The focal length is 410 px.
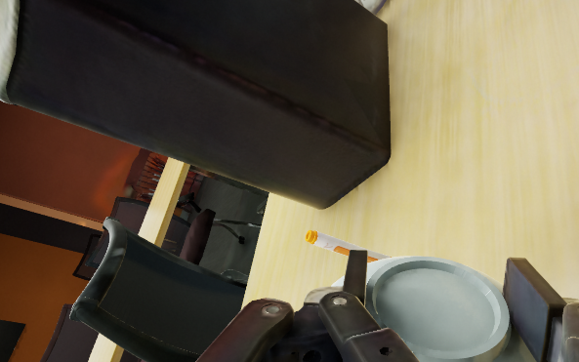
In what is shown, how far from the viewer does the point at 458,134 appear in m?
0.380

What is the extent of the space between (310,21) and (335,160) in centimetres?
17.9

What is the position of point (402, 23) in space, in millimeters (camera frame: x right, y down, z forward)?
(166, -229, 578)

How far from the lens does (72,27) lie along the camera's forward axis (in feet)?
1.240

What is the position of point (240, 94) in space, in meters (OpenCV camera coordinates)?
(-0.043, -0.085, 0.416)

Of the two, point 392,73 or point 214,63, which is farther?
point 392,73

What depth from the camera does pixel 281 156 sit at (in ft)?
1.606

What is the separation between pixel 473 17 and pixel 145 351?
2.169 ft

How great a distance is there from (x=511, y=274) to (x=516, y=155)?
19.7 centimetres

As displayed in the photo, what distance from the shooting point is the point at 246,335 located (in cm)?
10.5

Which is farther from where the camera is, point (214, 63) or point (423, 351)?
point (214, 63)

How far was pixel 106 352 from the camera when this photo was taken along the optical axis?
5.981 feet

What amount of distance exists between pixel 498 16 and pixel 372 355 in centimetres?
41.3

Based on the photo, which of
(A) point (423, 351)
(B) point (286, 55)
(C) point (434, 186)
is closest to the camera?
(A) point (423, 351)

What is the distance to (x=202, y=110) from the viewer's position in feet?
1.449

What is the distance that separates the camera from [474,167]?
1.131ft

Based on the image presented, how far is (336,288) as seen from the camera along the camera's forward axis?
0.445ft
